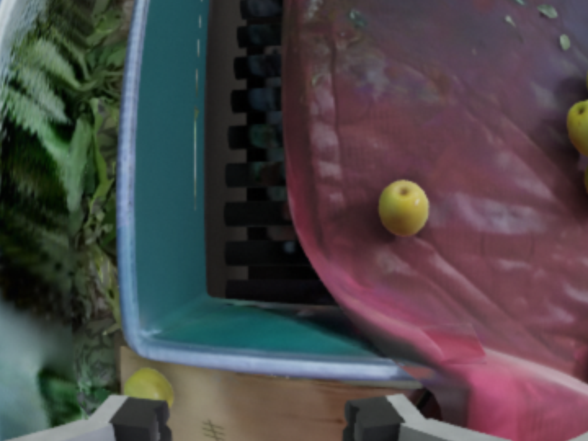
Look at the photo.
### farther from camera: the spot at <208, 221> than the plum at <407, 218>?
Yes.

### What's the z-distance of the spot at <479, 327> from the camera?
It's roughly 19.7 centimetres from the lens.

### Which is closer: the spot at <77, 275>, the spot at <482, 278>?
Should be the spot at <482, 278>.

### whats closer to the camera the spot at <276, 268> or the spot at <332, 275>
Closer: the spot at <332, 275>

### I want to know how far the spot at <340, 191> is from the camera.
Roughly 21.5 centimetres.

